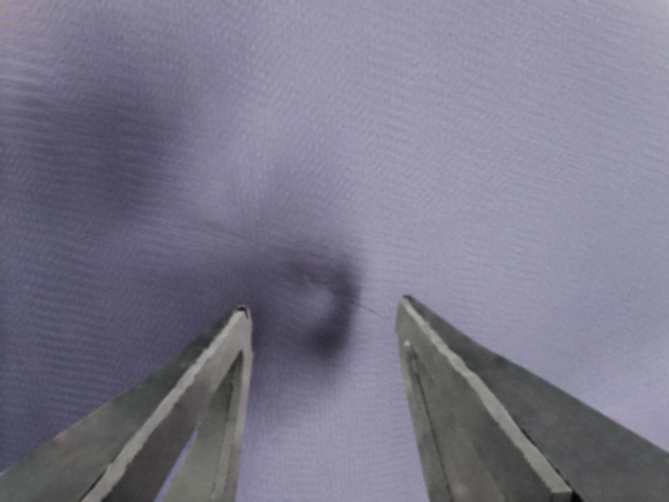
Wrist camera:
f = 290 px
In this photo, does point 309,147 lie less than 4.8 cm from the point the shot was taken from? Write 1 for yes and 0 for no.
0

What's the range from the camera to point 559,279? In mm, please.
About 135 mm

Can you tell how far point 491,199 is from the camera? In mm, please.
About 122 mm

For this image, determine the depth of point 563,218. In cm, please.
About 12.7 cm

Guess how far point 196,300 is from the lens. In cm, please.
About 12.1 cm

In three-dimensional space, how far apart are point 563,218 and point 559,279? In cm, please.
About 2.9 cm

